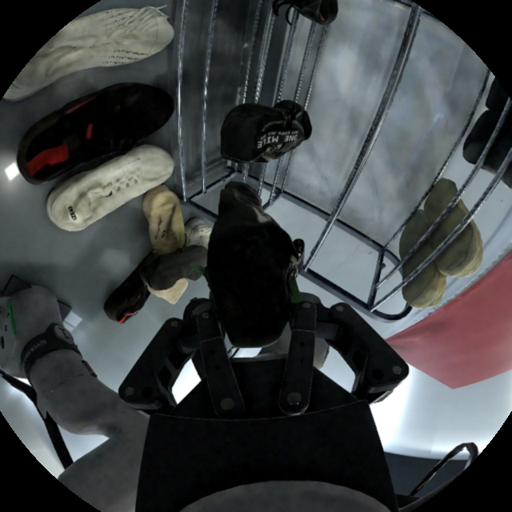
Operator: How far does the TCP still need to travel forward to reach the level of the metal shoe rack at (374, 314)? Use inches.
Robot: 4.2
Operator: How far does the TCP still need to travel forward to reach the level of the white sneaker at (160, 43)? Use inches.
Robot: 7.4
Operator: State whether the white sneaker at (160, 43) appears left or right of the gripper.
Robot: left
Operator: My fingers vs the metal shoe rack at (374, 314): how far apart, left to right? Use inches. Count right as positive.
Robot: +9.4
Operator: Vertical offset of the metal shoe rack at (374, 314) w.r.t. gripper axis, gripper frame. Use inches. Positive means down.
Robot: +6.9
